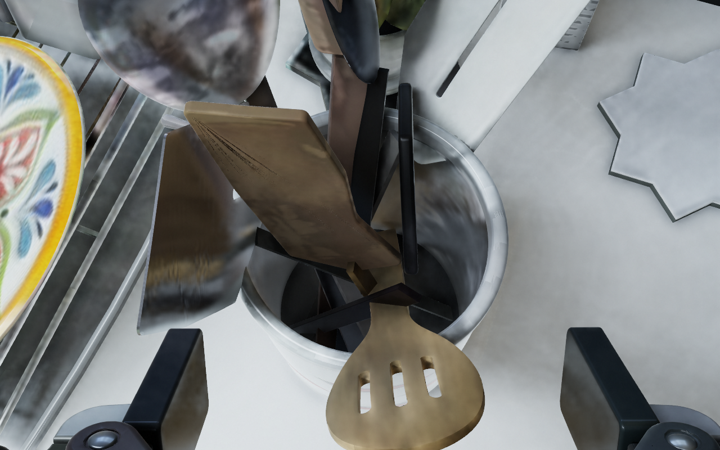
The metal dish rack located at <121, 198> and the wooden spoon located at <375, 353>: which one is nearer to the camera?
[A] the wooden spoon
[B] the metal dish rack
[A] the wooden spoon
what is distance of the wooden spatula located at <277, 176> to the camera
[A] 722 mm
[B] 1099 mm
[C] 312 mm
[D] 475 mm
[C] 312 mm
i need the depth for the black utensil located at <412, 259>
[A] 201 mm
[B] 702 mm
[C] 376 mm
[C] 376 mm
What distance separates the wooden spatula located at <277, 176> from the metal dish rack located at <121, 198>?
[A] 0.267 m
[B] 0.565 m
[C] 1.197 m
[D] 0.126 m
[A] 0.267 m
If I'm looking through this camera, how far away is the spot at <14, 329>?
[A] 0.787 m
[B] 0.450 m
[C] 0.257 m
[B] 0.450 m
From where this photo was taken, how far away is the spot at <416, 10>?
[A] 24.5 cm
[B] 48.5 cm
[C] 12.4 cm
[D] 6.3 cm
[B] 48.5 cm
